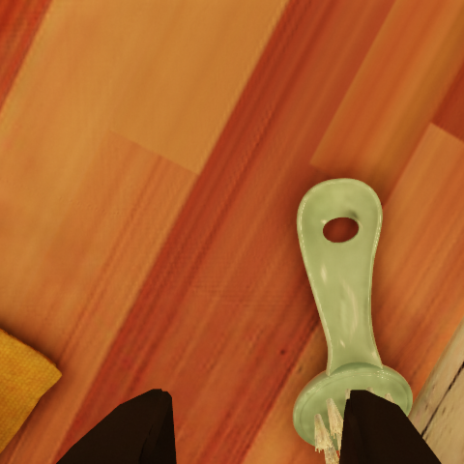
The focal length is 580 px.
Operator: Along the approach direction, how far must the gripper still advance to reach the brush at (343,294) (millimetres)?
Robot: 68 millimetres
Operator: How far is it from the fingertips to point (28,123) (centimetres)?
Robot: 11.0 centimetres
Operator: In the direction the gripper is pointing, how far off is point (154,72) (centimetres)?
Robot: 6.8 centimetres
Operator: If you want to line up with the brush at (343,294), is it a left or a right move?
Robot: right
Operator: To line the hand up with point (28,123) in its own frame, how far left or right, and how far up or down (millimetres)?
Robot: 68 millimetres to the left, 62 millimetres up
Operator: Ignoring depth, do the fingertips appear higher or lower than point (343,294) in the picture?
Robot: lower
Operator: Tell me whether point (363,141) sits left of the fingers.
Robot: no
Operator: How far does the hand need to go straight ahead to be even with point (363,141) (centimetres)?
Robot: 7.9 centimetres
